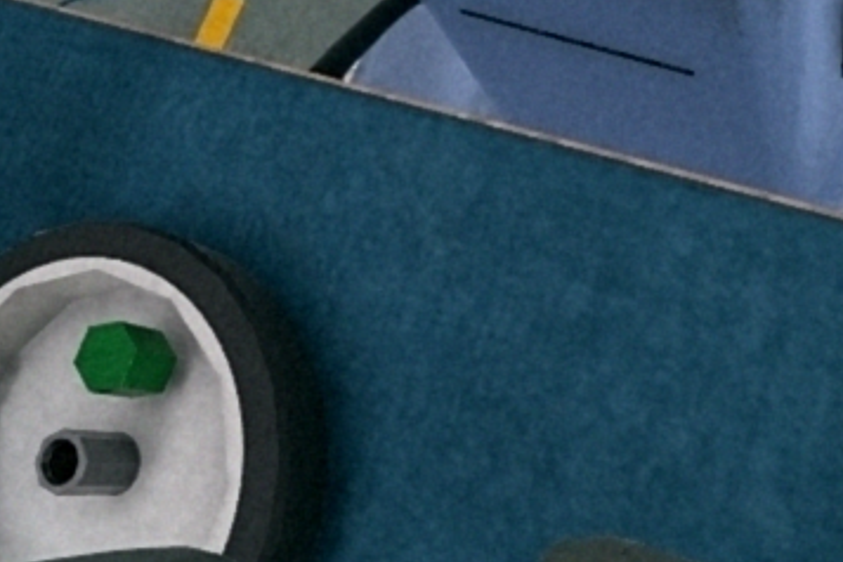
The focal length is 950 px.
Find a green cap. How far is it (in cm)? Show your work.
Pixel: (102, 371)
Opposite edges: (78, 353), (174, 365)
Apparent size = √((174 - 78)² + (365 - 353)²) = 97 px
True size ≈ 2.7 cm
Depth = focal length × true size / apparent size = 950 × 2.7 / 97 = 26.4 cm
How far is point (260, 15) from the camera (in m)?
1.314
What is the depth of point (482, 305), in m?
0.262
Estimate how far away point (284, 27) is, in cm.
129.6
